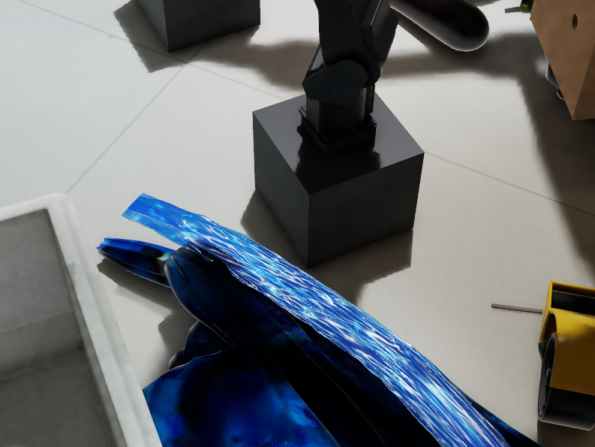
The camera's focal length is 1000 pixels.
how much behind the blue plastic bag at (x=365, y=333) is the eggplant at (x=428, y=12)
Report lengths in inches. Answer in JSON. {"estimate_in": 14.6}
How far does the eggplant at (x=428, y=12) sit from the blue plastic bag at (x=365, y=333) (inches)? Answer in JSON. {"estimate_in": 21.9}
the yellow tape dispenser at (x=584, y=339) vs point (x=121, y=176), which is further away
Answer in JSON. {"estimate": "point (x=121, y=176)"}
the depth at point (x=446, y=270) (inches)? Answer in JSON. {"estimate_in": 44.9}
